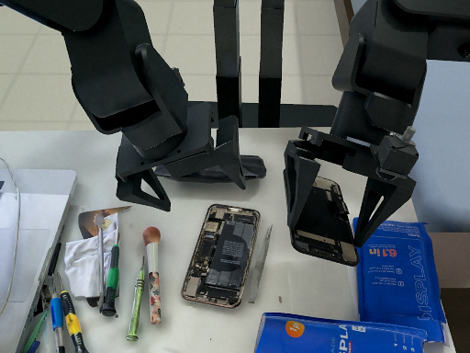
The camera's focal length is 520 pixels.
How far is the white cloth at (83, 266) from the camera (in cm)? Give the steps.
Actual size ~ 4.1 cm
Endpoints: (66, 267), (99, 266)
Size in pixels = sqrt((99 - 66)**2 + (267 - 266)**2) = 33 px
Depth = focal length * actual size / size in pixels = 520 * 4.1 / 33 = 64.6 cm
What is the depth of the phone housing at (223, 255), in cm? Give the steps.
Actual size ~ 7.5 cm
Endpoints: (194, 248), (250, 262)
Size in pixels = sqrt((250 - 194)**2 + (262 - 248)**2) = 58 px
Depth = focal length * actual size / size in pixels = 520 * 7.5 / 58 = 67.2 cm
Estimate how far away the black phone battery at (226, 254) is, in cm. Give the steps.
Actual size ~ 4.4 cm
Endpoints: (214, 251), (247, 259)
Size in pixels = sqrt((247 - 214)**2 + (259 - 251)**2) = 34 px
Depth = focal length * actual size / size in pixels = 520 * 4.4 / 34 = 67.3 cm
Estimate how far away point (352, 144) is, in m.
0.490
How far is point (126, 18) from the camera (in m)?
0.449
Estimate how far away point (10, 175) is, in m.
0.727
